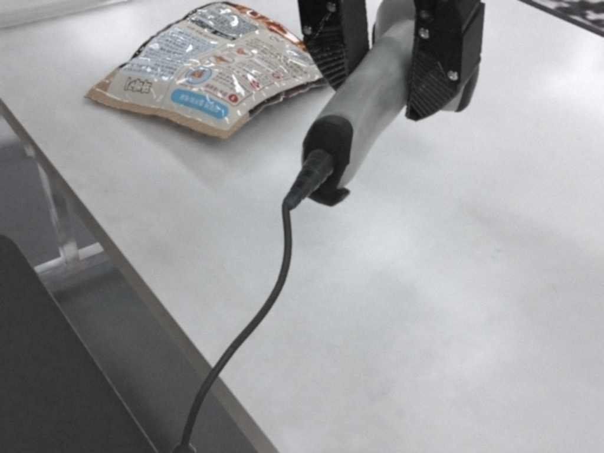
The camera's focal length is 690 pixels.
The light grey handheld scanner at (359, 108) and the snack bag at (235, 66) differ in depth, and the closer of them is the light grey handheld scanner.
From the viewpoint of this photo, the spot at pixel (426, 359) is 0.408 metres away.
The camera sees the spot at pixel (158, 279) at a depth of 0.448 metres.
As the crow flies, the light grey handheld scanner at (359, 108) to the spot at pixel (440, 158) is 0.246 metres.
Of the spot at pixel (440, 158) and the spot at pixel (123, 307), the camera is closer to the spot at pixel (440, 158).
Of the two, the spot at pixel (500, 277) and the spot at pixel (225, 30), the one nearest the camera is the spot at pixel (500, 277).
